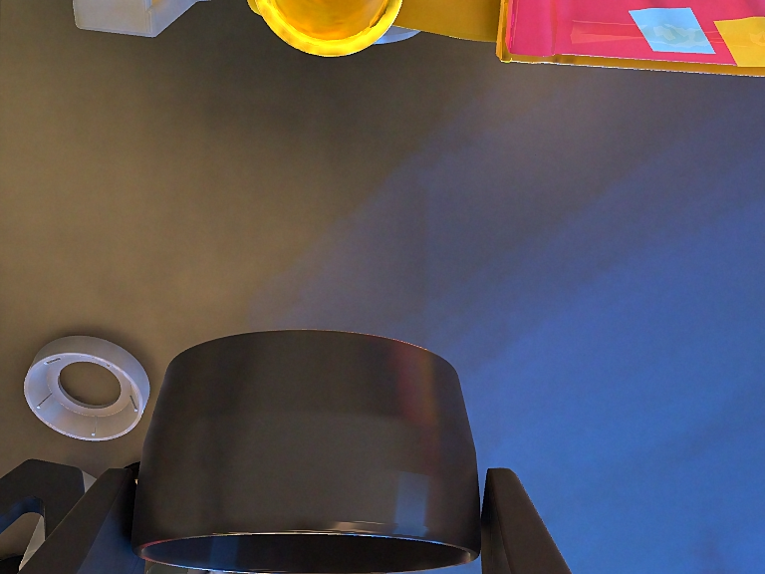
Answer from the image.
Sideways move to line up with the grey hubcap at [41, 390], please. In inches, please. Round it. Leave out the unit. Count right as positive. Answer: -4
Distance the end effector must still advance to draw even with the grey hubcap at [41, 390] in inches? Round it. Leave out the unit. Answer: 5
